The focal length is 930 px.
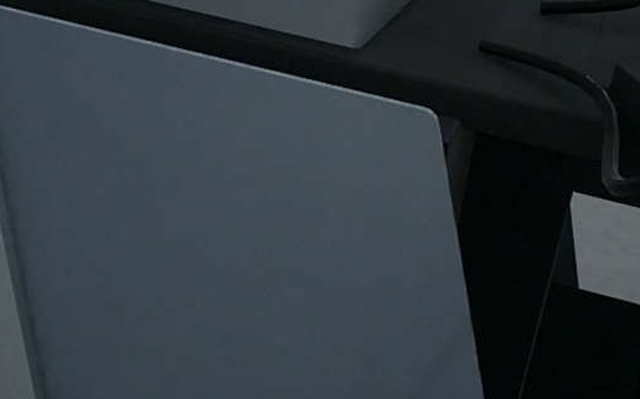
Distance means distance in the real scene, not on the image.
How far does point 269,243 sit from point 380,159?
0.08 m

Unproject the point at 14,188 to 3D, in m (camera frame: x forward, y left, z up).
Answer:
(0.543, 0.168, 0.006)

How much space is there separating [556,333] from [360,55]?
0.36m

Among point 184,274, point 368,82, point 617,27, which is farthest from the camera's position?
point 617,27

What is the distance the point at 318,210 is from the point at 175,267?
98 millimetres

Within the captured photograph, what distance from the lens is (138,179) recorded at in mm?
511

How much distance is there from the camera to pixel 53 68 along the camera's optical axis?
49.8cm

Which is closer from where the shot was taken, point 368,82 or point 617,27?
point 368,82

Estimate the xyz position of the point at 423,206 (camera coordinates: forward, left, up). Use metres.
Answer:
(0.459, -0.051, -0.003)

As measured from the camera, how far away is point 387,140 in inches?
17.71

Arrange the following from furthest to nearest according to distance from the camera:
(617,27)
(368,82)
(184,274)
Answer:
(617,27) > (184,274) > (368,82)

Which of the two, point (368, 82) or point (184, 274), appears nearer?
point (368, 82)

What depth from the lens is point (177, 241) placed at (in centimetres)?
52.1

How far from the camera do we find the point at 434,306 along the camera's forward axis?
483mm

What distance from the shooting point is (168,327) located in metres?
0.55

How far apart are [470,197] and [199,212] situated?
0.555 ft

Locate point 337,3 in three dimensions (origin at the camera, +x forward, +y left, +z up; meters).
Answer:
(0.482, -0.010, 0.101)

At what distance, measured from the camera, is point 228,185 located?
0.49 metres

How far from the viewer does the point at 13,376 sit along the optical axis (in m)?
0.60

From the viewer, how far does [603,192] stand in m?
0.51

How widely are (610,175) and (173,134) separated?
23.7cm

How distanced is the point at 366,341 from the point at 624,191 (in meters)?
0.22
